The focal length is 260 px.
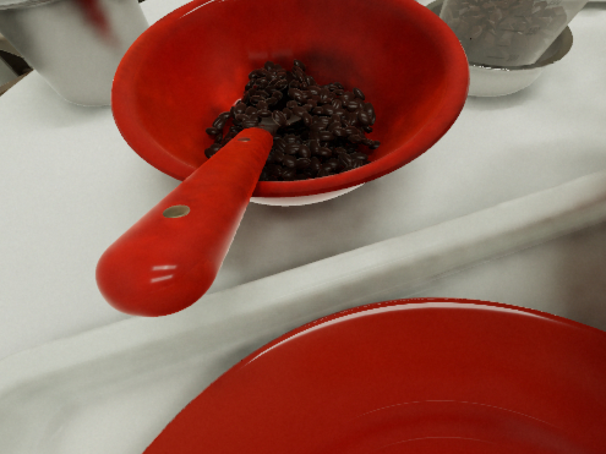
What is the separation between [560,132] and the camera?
0.171m

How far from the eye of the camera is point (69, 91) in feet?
0.593

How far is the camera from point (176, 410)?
4.00 inches

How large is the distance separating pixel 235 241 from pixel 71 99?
179mm

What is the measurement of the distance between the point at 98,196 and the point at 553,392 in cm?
23.5

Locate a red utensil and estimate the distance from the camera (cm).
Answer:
[148, 271], 3.4 cm

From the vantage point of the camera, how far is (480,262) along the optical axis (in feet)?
0.412

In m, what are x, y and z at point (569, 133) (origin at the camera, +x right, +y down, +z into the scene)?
(0.170, -0.059, 0.170)

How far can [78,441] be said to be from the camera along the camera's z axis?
97mm

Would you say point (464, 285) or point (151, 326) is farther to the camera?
point (464, 285)

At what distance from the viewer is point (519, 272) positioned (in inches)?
4.94

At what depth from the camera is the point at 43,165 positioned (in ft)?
0.555

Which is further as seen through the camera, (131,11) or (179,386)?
(131,11)

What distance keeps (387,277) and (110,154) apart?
0.632 feet

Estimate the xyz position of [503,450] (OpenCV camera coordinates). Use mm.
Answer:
(70, 78, 91)

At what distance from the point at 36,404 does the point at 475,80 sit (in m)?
0.283

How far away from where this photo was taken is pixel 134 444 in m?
0.097
